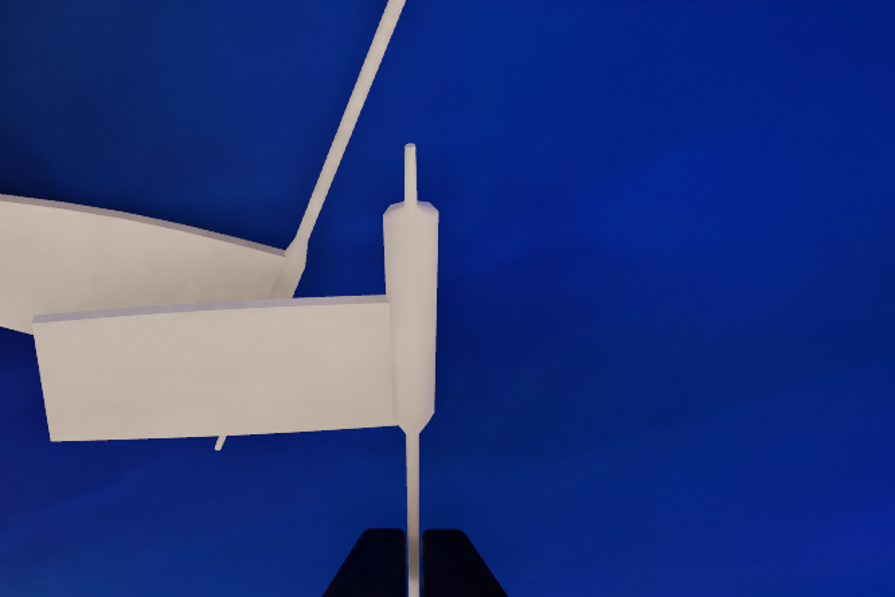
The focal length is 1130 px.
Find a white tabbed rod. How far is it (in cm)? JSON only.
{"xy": [333, 358], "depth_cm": 8.2}
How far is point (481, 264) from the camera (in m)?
0.091
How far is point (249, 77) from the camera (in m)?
0.076
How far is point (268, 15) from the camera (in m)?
0.072
